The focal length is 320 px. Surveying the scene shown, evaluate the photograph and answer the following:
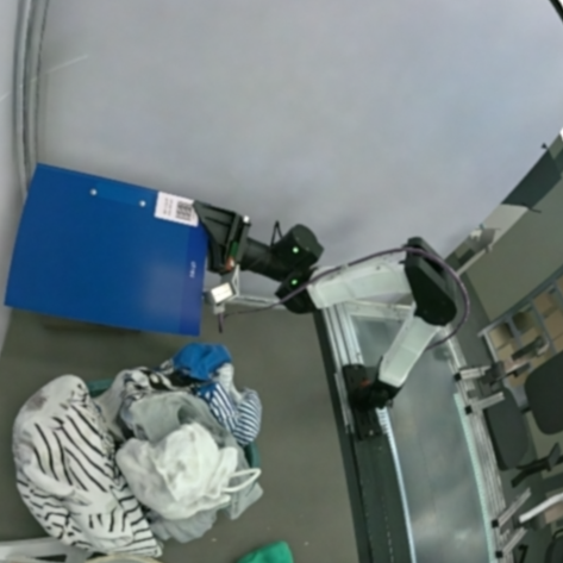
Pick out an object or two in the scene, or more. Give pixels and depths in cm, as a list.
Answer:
- white cloth (150, 470): 32.2 cm
- blue cloth (188, 367): 49.3 cm
- blue folder (93, 246): 42.8 cm

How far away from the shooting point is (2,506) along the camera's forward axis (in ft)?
0.957

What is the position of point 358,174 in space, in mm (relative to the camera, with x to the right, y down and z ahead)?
(151, -202, 583)

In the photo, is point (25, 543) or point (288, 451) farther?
point (288, 451)

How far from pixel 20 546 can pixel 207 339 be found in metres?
0.560

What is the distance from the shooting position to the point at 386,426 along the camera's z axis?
0.745 metres

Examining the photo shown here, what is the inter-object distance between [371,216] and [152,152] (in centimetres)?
46.8

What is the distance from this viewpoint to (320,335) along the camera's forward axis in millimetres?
847

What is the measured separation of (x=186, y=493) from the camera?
32.4cm

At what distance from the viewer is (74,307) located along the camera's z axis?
405mm

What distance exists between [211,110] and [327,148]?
8.30 inches

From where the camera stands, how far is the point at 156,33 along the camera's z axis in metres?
0.314

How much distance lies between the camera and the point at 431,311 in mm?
471

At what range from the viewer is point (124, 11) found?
275 mm

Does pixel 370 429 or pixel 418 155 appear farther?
pixel 370 429

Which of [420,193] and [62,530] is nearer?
[62,530]

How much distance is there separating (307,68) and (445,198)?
455mm

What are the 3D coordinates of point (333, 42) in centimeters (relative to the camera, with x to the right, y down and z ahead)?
(8.4, -33.8, 36.9)
